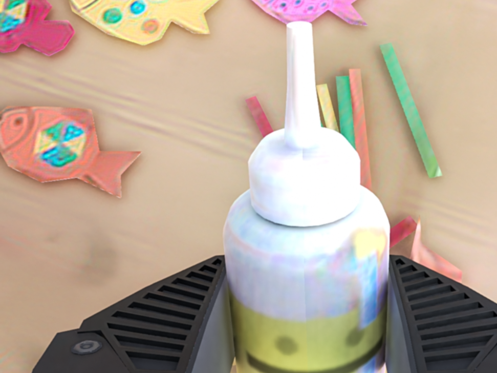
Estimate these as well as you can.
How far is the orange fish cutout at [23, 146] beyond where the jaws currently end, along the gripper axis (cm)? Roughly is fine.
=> 12 cm
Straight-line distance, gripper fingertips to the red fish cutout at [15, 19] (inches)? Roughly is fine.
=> 9 in
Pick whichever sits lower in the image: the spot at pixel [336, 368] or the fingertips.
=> the spot at pixel [336, 368]
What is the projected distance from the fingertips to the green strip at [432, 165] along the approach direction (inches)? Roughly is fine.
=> 5 in
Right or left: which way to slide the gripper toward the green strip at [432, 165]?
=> right
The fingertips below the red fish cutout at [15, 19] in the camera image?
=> yes
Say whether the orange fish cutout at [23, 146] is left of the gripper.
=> yes
